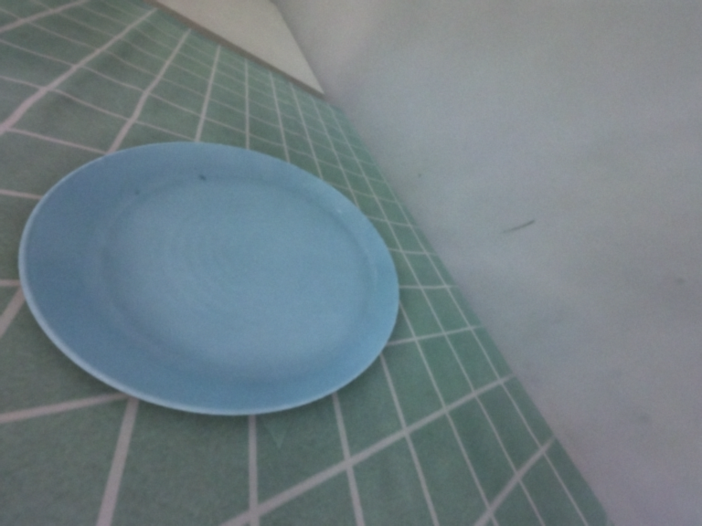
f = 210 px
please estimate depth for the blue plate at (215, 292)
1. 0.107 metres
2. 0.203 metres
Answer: 1. 0.107 metres
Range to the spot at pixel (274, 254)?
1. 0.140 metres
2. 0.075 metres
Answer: 1. 0.140 metres
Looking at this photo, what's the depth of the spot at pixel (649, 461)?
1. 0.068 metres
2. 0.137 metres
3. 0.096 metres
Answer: 2. 0.137 metres
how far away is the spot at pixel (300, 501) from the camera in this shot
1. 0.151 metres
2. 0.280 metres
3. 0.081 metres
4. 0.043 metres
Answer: 3. 0.081 metres
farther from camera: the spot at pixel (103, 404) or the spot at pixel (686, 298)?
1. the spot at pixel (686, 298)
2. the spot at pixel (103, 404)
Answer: 1. the spot at pixel (686, 298)
